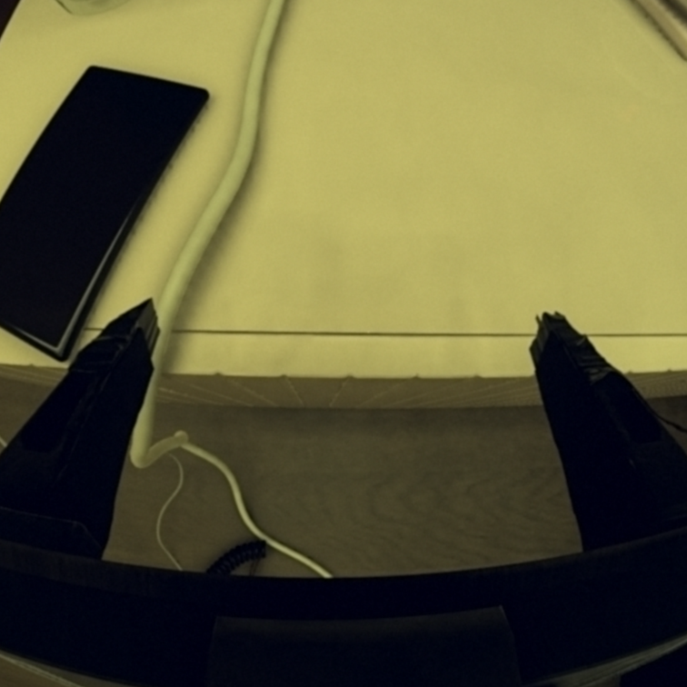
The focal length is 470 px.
> For this photo, is the white cabinet at (247,373) or the point at (319,570) closer to the camera?
The white cabinet at (247,373)
> Depth reading at the black smartphone at (49,268)?
168 millimetres
> Distance of the point at (446,122) from the lens?
198 millimetres
